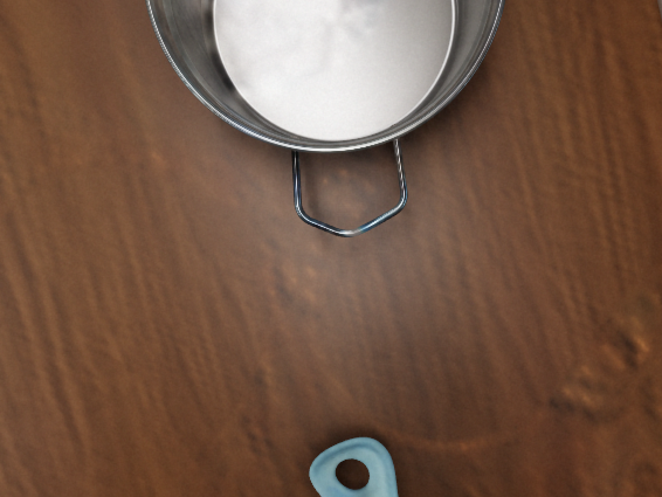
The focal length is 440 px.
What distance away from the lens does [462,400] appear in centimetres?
15.7

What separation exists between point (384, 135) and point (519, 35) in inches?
2.69

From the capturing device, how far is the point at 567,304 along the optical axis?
152 millimetres

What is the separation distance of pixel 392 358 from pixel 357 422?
0.028 m

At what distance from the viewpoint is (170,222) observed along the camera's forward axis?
0.164m

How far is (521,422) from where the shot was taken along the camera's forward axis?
6.11 inches

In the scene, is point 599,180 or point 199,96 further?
point 599,180

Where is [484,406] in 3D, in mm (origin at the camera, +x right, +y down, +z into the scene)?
(57, 59, 156)

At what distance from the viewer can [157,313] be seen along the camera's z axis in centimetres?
16.5

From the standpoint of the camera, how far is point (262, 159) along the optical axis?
16.0 centimetres

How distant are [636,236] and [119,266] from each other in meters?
0.188

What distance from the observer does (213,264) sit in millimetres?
163

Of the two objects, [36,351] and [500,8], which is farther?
[36,351]

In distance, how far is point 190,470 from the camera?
167 mm

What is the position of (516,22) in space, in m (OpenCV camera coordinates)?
(0.065, -0.078, 0.150)

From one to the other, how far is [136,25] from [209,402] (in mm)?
138

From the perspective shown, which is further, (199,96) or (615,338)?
(615,338)

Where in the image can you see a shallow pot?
[256, 7]
